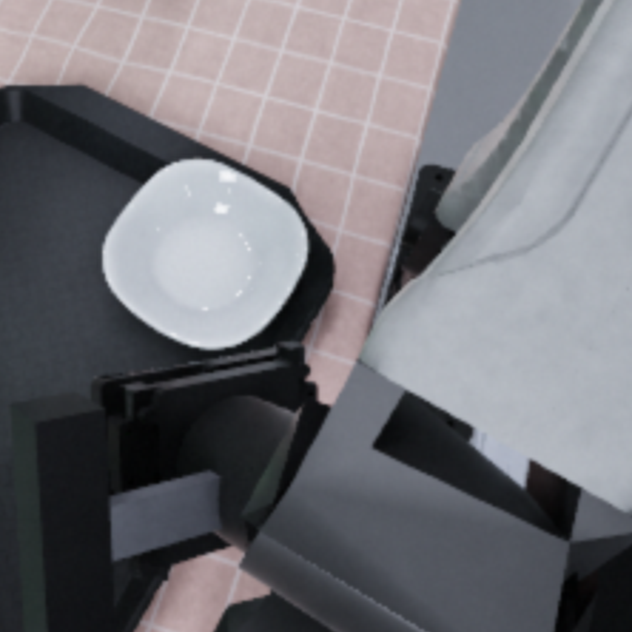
From the look of it, point (451, 360) is 7.1 in from the camera.
In this image, the depth of point (408, 337) is roughly 7.2 in.
Point (277, 414) is at a depth of 12.5 in.
In this image, the depth of point (328, 502) is roughly 7.5 in.
The estimated depth of point (337, 550) from the camera is 7.4 in.
The distance from the camera to point (417, 505) is 7.4 in.
